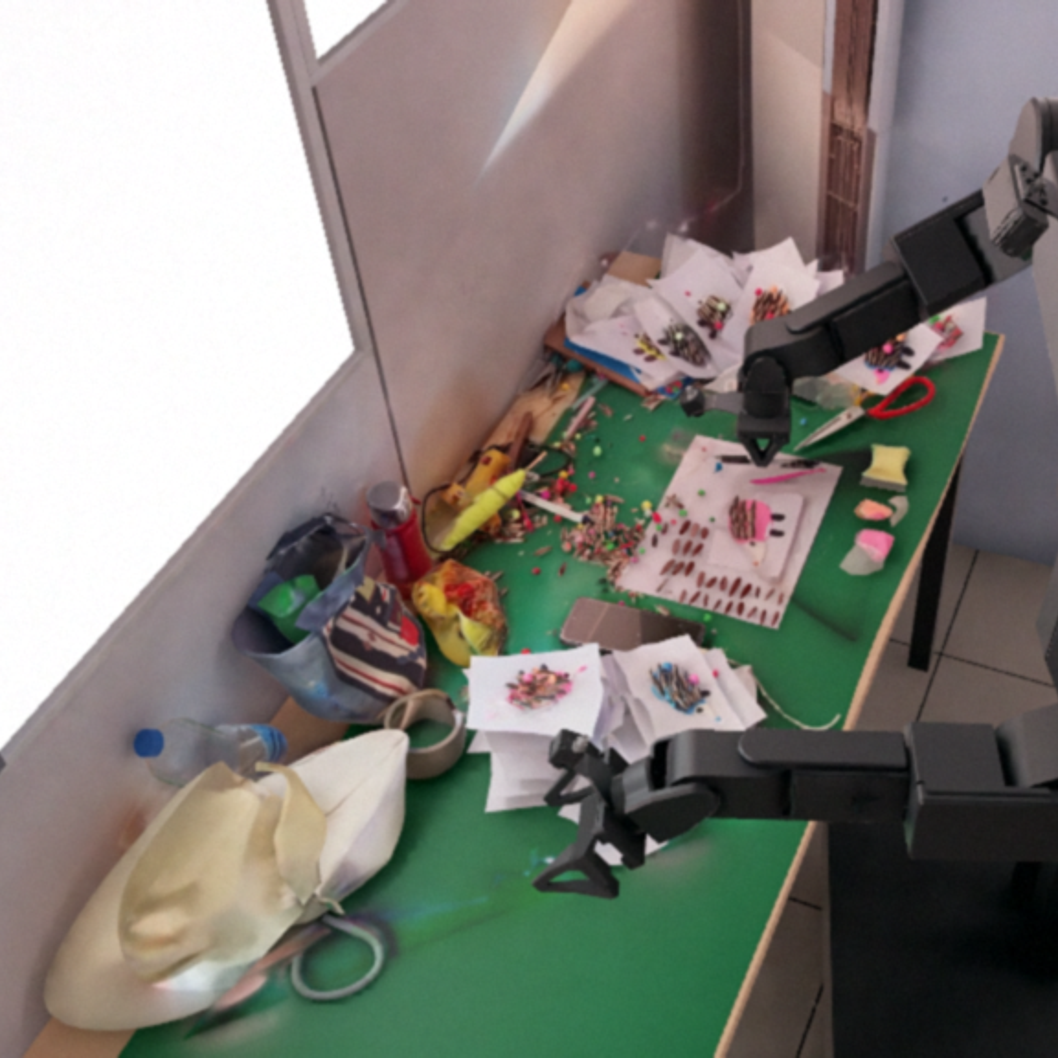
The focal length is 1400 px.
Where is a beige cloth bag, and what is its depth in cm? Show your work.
Location: (190, 921)
Edges: (174, 795), (275, 942)
Span in pixels = √((275 - 174)² + (942 - 795)²) = 178 px
Physical span ≈ 17.8 cm
Distance = focal length × physical span / span in pixels = 1400 × 17.8 / 178 = 140.0 cm
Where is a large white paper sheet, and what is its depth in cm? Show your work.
Location: (820, 495)
Edges: (661, 499), (805, 558)
Span in pixels = √((805 - 661)² + (558 - 499)²) = 156 px
Physical span ≈ 21.6 cm
Distance = focal length × physical span / span in pixels = 1400 × 21.6 / 156 = 193.8 cm
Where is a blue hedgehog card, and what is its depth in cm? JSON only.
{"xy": [676, 675], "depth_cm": 158.7}
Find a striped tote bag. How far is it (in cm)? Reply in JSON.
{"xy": [349, 658], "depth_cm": 157.9}
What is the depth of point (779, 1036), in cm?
213.5
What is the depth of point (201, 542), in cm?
138.5
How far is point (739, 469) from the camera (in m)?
1.92
